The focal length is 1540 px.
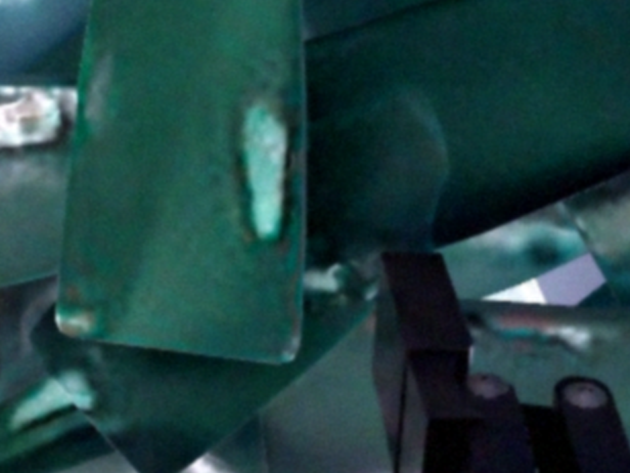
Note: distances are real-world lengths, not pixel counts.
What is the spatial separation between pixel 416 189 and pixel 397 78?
1.7cm

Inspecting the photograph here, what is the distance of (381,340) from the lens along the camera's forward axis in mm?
188

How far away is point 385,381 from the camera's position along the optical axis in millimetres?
186

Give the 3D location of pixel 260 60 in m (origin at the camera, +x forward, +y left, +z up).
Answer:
(0.217, 0.008, 0.025)

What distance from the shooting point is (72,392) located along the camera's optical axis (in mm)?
254

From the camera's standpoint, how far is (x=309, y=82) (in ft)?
0.773

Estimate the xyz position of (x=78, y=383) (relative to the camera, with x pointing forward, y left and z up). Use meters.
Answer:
(0.253, 0.039, -0.024)

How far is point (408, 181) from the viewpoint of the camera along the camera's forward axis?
23.5 cm

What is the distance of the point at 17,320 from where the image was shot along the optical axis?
25.0cm

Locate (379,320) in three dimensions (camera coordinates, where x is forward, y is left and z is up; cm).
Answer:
(19.0, -0.8, -1.0)

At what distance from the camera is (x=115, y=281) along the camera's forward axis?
0.753ft

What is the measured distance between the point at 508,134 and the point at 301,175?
0.032 meters

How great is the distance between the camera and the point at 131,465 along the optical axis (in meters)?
0.259

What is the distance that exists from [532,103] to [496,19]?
0.53 inches

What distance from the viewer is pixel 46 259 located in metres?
0.232
